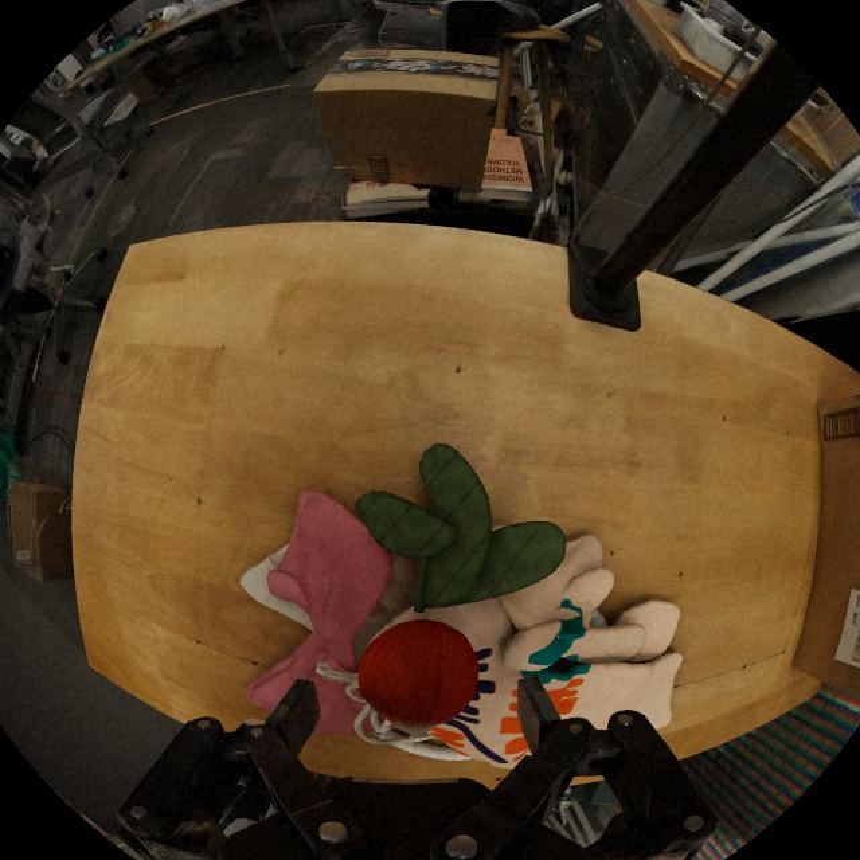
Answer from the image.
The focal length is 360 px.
Input: Operator question: is the plush radish toy at (495, 567) on the right of the gripper?
Output: Yes
Input: Robot, how far up or down in your own frame do you need to shift to line up with the plush radish toy at (495, 567), in m?
Output: 0.043 up
Input: On the wrist camera, does the arm need to shift up or down to be pointed dead at the thin white cord at (351, 694)?
Output: down
Input: What's the lateral misalignment of the thin white cord at (351, 694) relative to the jaws, in m?
Output: 0.049 left
Input: tcp to the thin white cord at (351, 694) along the approach axis, how far
I need it in m. Leave out the unit.
Output: 0.072
Input: I'm trying to aim at the surface at (174, 448) — tell me the sideways and up/down shift. I need it in m.
Output: 0.245 left, then 0.114 up
Input: Which way should the end effector shift to line up with the surface at (544, 601), left or right?
Output: right
Input: how far should the hand go to the side and up or down to be in front of the surface at (669, 308)
I need it in m.
Output: 0.259 right, then 0.261 up
